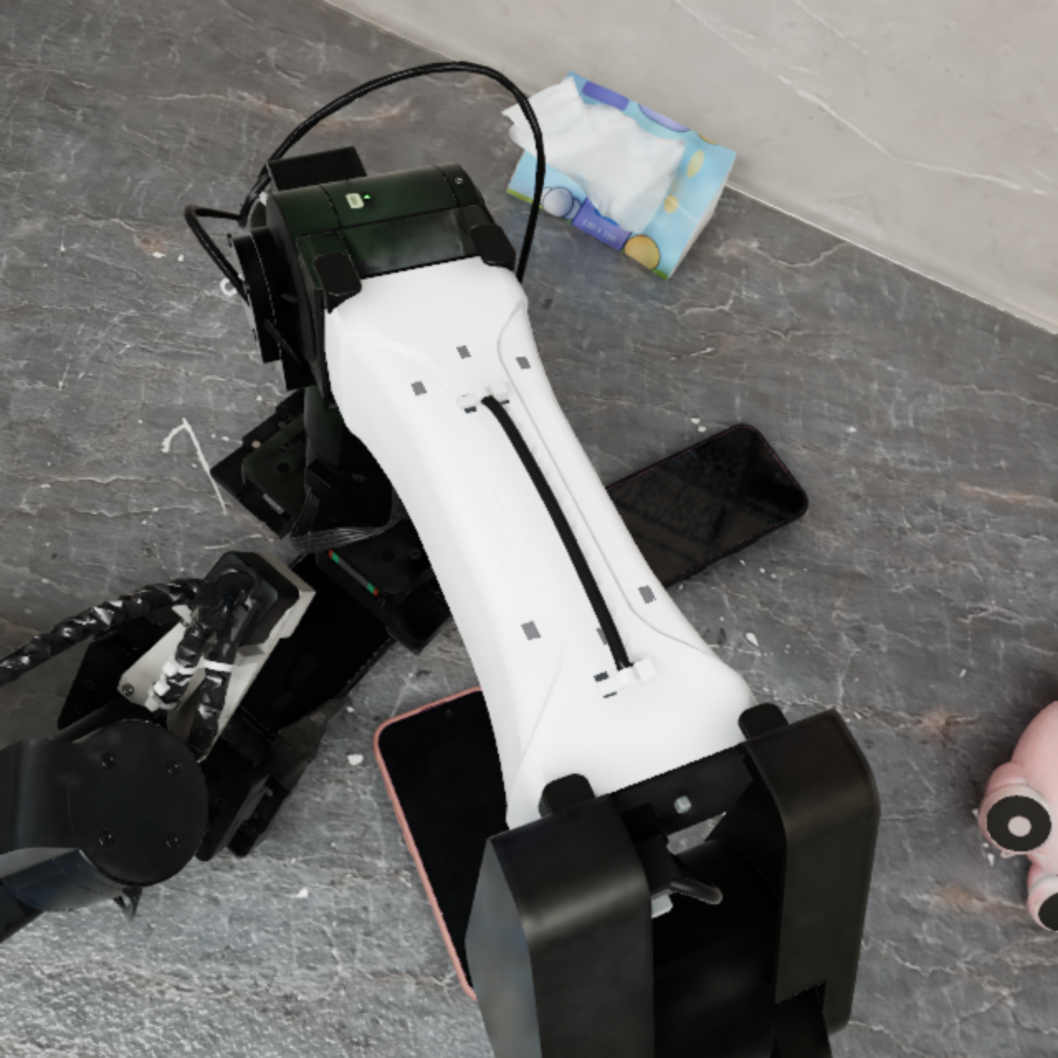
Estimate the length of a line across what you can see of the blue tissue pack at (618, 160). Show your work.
True span ~ 9.6 cm
Opposite edges: (582, 231), (646, 107)
Span in pixels = sqrt((646 - 582)**2 + (231 - 107)**2) = 140 px
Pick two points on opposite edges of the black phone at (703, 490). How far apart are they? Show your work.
True span ~ 7.0 cm
Opposite edges: (683, 453), (733, 547)
Span in pixels = sqrt((733 - 683)**2 + (547 - 453)**2) = 106 px
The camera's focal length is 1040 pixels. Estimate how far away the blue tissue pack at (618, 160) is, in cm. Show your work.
Depth = focal length * true span / span in pixels = 1040 * 9.6 / 140 = 71.3 cm
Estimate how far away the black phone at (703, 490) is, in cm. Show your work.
Depth = focal length * true span / span in pixels = 1040 * 7.0 / 106 = 68.7 cm
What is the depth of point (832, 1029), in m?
0.29
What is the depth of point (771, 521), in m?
0.65
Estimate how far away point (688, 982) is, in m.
0.27
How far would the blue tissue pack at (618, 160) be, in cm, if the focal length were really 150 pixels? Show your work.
Depth = focal length * true span / span in pixels = 150 * 9.6 / 140 = 10.3 cm
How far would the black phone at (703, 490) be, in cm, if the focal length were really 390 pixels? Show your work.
Depth = focal length * true span / span in pixels = 390 * 7.0 / 106 = 25.8 cm
